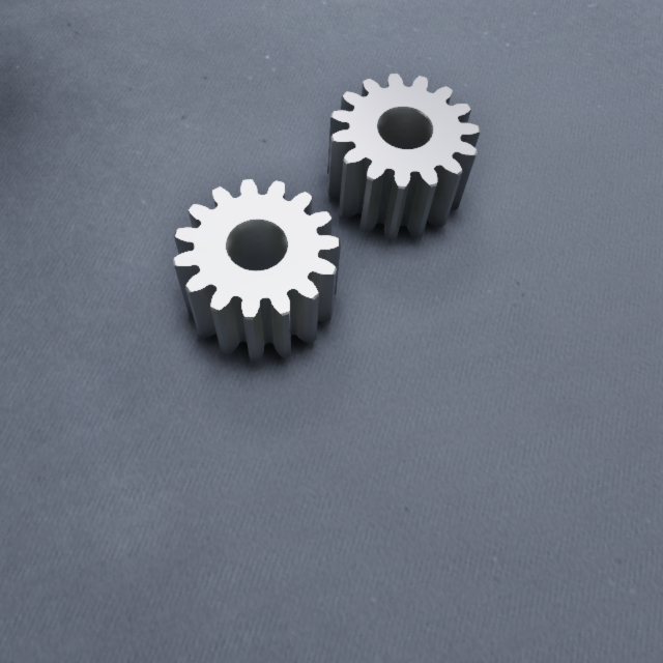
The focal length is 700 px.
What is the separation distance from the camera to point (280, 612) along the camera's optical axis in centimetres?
16.0

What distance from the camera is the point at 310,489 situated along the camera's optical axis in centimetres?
17.4

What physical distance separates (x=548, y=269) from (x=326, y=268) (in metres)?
0.073

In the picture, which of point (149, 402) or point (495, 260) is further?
point (495, 260)

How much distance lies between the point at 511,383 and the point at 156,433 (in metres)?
0.095

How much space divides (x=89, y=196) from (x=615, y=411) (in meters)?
0.164

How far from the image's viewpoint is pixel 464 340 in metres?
0.194

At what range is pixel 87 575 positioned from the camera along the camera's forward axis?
162mm

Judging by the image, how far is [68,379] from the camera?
184 millimetres

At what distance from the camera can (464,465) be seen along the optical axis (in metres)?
0.178

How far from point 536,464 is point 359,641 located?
0.204ft

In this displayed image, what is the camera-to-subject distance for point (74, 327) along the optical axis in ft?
0.626

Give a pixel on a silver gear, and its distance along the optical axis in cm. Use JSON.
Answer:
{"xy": [232, 283], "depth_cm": 17.0}

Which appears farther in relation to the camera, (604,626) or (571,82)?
(571,82)

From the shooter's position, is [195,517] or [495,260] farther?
[495,260]

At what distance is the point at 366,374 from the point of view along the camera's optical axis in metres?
0.188

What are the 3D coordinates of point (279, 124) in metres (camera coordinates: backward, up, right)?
(-0.227, 0.067, -0.017)

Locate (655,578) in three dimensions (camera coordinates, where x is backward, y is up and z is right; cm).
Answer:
(-16.7, -6.0, 7.8)
